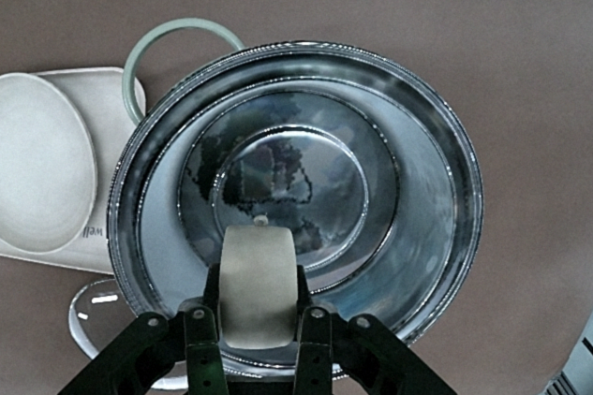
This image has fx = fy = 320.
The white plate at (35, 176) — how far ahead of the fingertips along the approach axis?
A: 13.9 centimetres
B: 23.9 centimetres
A
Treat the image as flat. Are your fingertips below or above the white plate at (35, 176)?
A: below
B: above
A
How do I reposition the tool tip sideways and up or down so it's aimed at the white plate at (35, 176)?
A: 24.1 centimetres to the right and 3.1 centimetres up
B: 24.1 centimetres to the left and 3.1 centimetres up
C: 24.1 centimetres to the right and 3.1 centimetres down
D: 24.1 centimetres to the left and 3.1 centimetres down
B
